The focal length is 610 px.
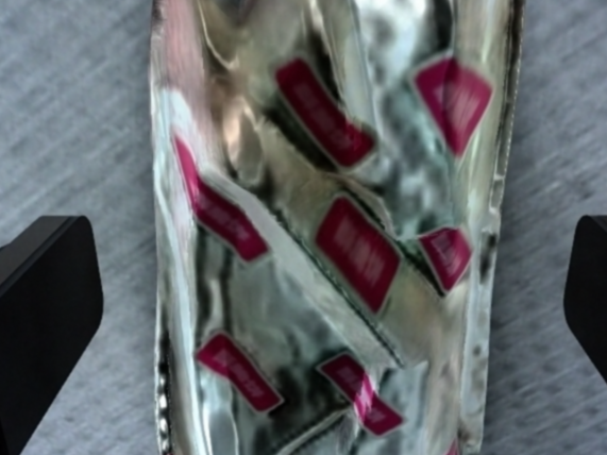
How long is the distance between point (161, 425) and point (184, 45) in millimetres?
105

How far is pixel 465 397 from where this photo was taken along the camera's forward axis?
0.17m

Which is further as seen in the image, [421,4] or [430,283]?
[430,283]

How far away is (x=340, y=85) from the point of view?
10.5 cm

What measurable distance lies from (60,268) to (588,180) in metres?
0.13

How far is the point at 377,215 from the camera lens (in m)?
0.13

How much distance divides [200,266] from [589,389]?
0.13m

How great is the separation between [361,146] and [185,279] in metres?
0.06

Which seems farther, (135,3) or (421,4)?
(135,3)

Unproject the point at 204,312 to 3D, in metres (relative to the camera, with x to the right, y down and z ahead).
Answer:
(-0.024, 0.020, 0.146)

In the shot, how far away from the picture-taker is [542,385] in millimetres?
187

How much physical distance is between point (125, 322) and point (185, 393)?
1.39 inches

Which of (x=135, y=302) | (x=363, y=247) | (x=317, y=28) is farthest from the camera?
(x=135, y=302)

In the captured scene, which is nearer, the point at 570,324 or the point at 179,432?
the point at 570,324

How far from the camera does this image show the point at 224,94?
11.1cm

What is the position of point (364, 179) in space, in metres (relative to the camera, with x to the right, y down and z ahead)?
(0.012, -0.010, 0.119)

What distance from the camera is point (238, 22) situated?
0.11 metres

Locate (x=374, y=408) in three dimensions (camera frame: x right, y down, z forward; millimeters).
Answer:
(17, 44, 146)

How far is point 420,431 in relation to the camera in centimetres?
15.1

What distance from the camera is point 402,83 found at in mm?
110

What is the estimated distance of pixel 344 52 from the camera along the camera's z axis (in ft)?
0.34

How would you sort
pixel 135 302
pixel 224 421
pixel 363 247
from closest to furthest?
pixel 363 247 < pixel 224 421 < pixel 135 302
